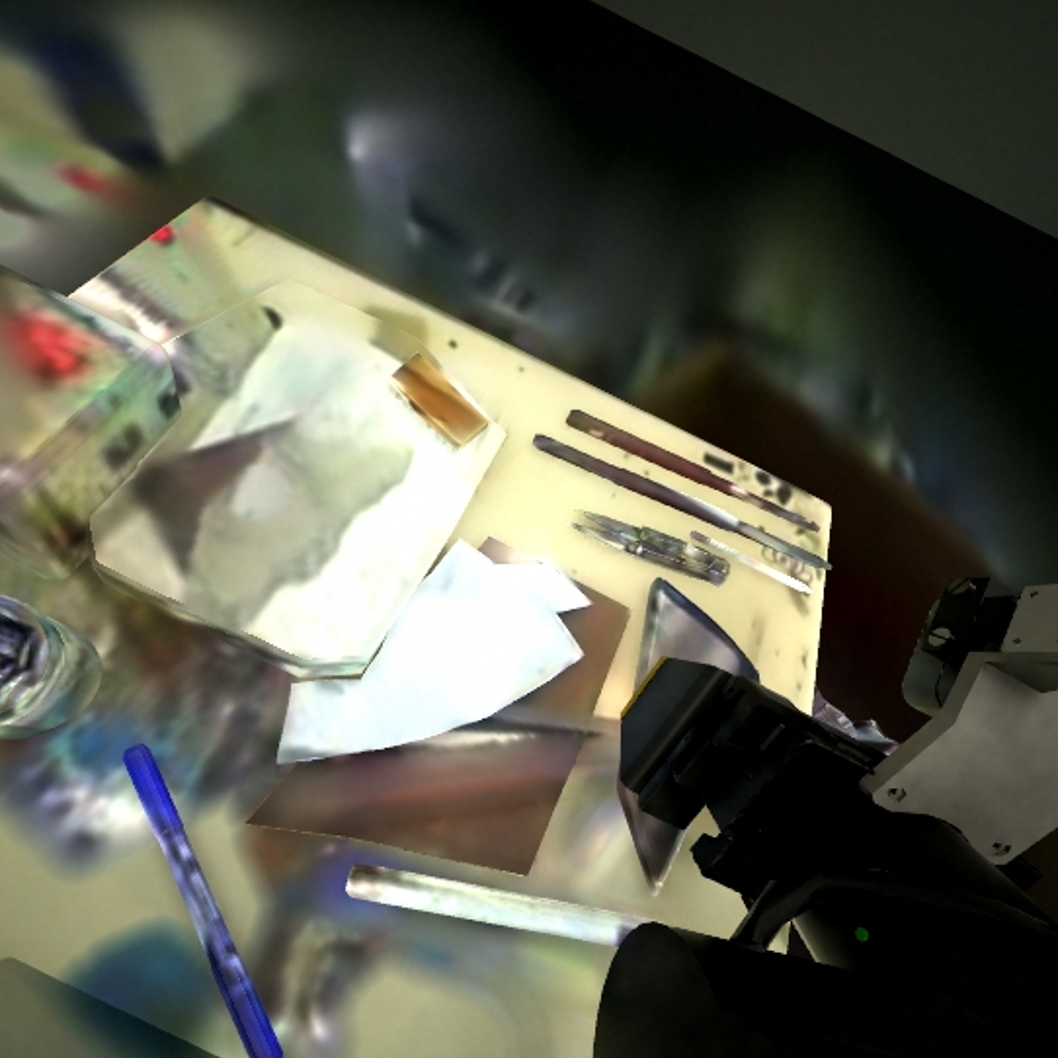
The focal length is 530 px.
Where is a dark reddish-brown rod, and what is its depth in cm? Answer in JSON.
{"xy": [617, 436], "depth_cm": 38.9}
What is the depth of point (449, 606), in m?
0.287
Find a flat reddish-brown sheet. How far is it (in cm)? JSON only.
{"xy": [500, 807], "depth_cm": 26.7}
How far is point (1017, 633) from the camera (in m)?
0.138
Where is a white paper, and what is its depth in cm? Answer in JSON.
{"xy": [418, 674], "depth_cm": 26.9}
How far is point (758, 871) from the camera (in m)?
0.179
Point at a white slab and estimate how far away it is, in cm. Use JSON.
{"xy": [348, 473], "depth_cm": 30.3}
